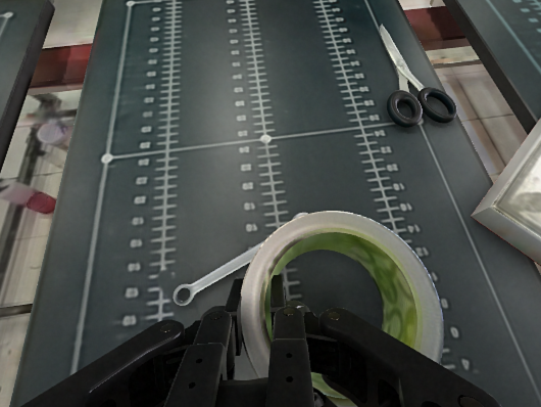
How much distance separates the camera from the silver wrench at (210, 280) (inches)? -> 8.4 inches
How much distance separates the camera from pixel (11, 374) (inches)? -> 37.1 inches
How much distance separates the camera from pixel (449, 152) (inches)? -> 9.8 inches
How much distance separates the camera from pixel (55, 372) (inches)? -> 7.9 inches
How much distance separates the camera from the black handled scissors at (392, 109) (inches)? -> 10.2 inches
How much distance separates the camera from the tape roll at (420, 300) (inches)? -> 5.1 inches
